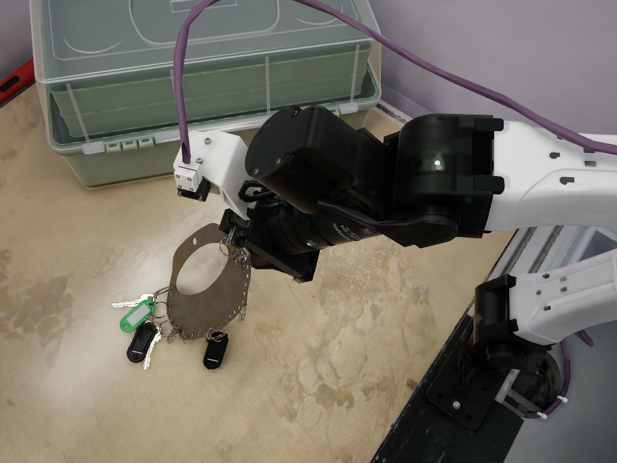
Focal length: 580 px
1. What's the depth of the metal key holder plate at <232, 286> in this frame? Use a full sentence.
The depth at the metal key holder plate at <232, 286> is 630 mm.
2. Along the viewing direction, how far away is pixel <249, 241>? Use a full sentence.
Seen from the camera, pixel <249, 241> lies at a depth of 482 mm.
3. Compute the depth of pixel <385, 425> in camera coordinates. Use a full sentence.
Seen from the camera, pixel <385, 425> lies at a depth of 687 mm.
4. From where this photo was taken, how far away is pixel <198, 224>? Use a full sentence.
The depth of pixel <198, 224> is 785 mm.
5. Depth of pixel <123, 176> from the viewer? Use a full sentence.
Pixel <123, 176> has a depth from the camera of 783 mm.
